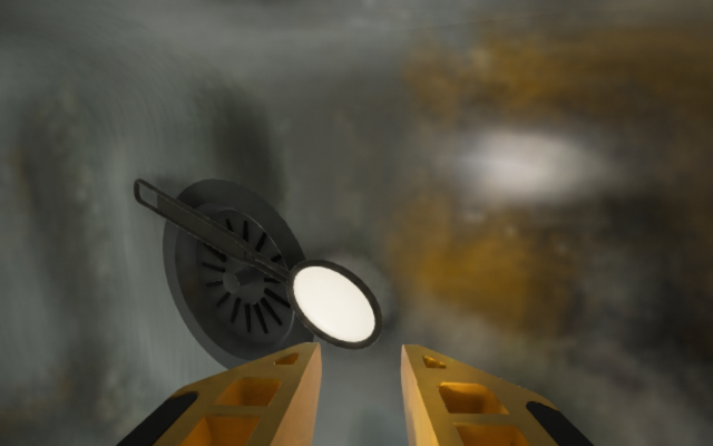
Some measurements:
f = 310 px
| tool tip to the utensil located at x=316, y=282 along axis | 4.0 centimeters. |
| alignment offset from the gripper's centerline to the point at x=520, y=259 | Right by 4.9 centimeters and up by 2.6 centimeters. |
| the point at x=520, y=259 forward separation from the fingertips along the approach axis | 1.5 centimeters. |
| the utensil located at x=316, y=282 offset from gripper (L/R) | Left by 1.9 centimeters. |
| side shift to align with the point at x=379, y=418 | Right by 0.8 centimeters. |
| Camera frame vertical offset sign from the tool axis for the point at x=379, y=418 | Down. |
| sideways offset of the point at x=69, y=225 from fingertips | Left by 19.2 centimeters. |
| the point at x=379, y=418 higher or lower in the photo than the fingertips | Lower. |
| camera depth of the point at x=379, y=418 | 13.3 centimeters. |
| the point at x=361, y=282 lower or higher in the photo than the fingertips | Higher. |
